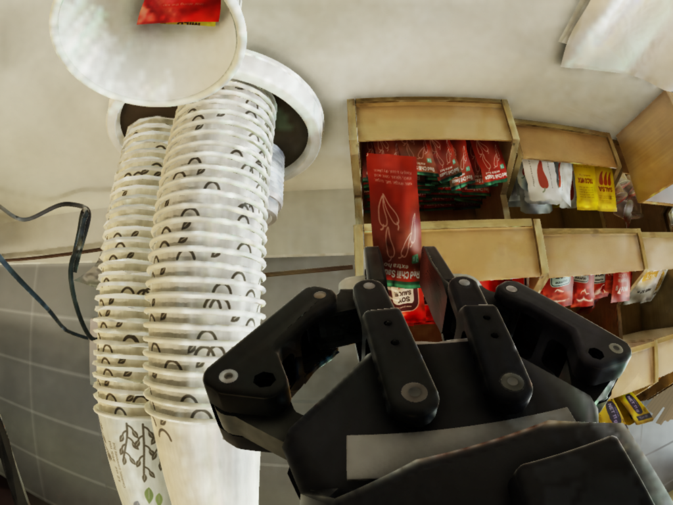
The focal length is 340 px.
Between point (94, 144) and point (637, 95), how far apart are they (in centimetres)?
65.0

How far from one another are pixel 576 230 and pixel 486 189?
0.113 m

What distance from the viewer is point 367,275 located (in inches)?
5.49

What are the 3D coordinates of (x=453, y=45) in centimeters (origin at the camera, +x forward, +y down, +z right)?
(23.4, -17.2, 9.7)

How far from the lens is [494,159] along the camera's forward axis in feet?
0.993

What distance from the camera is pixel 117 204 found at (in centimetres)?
25.2

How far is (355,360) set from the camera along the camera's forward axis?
458 mm

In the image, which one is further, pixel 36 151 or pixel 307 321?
pixel 36 151

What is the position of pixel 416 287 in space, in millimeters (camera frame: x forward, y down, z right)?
(172, 18, 42)

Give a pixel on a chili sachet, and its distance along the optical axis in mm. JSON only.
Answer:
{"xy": [397, 191], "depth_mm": 170}

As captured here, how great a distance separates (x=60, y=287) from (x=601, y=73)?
2.891 ft

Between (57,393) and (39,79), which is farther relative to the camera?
(57,393)

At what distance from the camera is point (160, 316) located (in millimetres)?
191

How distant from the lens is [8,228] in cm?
53.4

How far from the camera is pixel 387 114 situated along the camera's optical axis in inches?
11.86

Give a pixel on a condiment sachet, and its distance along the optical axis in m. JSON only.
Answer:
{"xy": [627, 401], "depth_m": 0.234}

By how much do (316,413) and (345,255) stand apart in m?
0.425

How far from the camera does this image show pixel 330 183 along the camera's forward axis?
0.492m

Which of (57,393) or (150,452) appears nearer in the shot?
(150,452)
